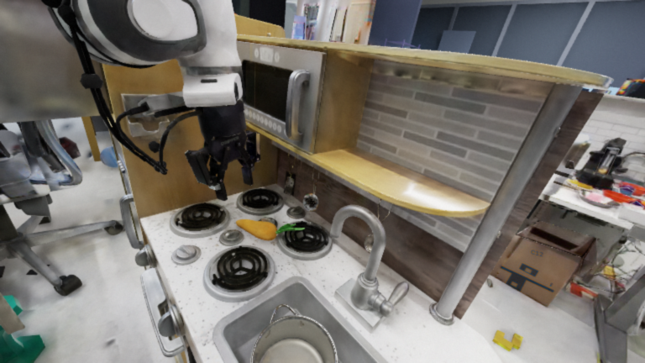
the carton @ (524, 270) depth: 127.3 cm.
point-to-point distance the surface at (228, 106)–the toy carrot @ (269, 228): 29.1 cm.
the office chair @ (32, 171) distance from viewpoint: 85.9 cm.
the surface at (228, 106) z distance from camera: 37.0 cm.
the faucet handle @ (387, 307) depth from viewpoint: 39.5 cm.
depth offset the surface at (470, 308) relative to the surface at (448, 348): 76.6 cm.
which nearer the toy carrot @ (269, 228) vs the red packaging @ (573, 286): The toy carrot.
closest between the surface at (60, 44) and the tap spout @ (378, 233): The tap spout @ (378, 233).
